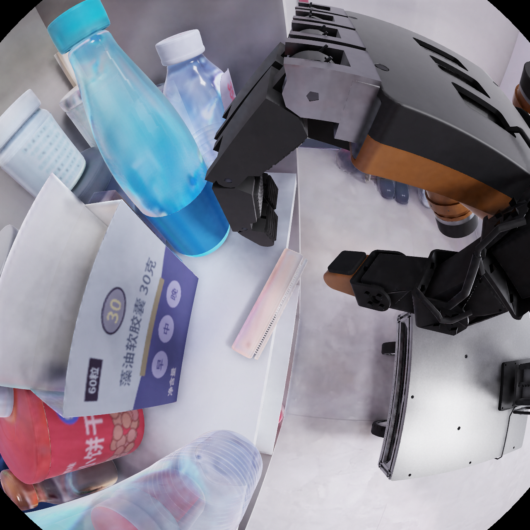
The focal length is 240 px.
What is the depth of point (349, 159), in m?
1.281
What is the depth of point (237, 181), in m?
0.104
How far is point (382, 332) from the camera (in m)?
0.959
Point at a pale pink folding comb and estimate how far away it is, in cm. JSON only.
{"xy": [281, 283], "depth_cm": 19.9}
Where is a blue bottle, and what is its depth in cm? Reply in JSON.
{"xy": [137, 136], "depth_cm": 10.5}
